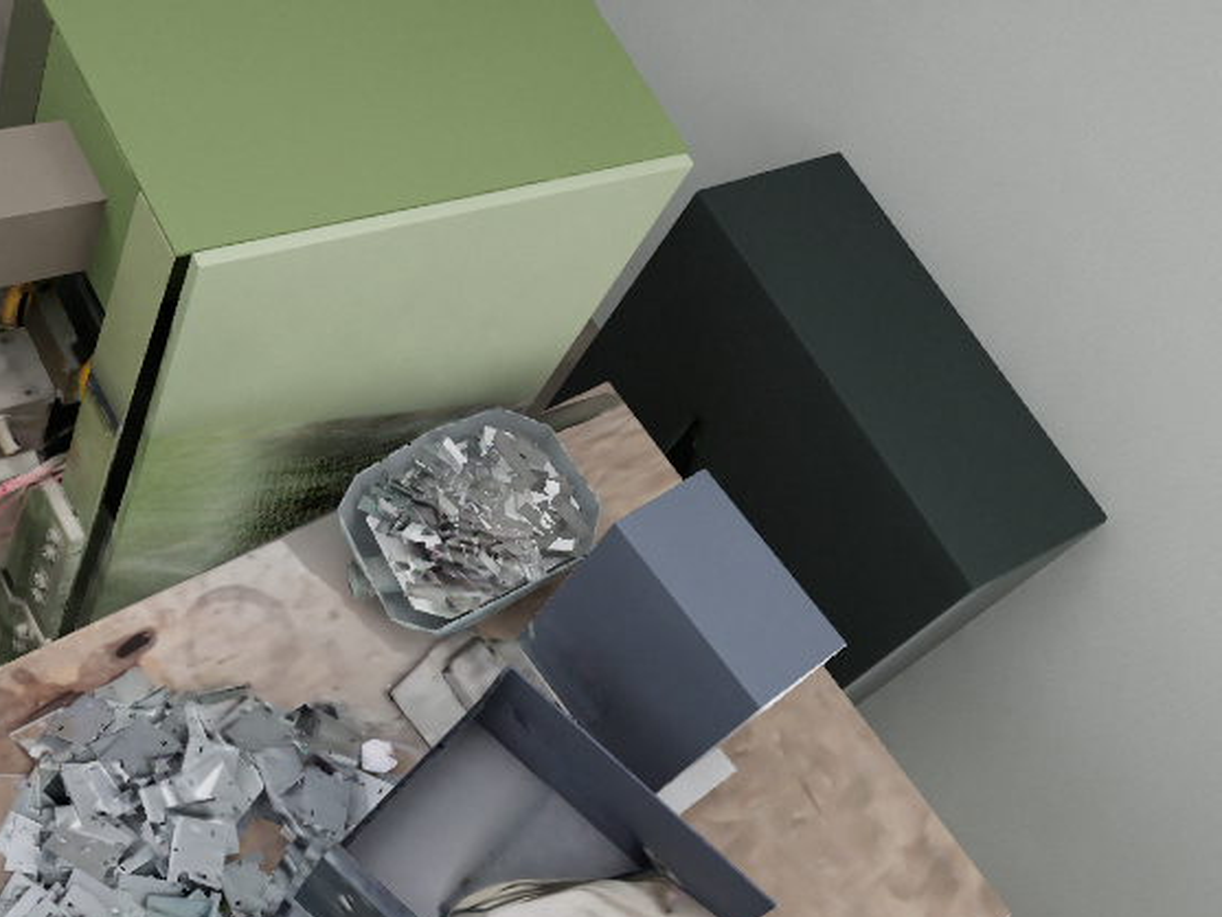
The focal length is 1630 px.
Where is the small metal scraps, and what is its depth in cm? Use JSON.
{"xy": [518, 505], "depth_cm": 198.8}
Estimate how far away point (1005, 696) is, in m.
2.715
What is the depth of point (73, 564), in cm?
191.1
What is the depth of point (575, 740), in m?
1.742
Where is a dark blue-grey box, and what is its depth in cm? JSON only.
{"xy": [505, 775], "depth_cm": 182.9}
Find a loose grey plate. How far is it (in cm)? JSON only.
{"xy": [132, 751], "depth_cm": 168.4}
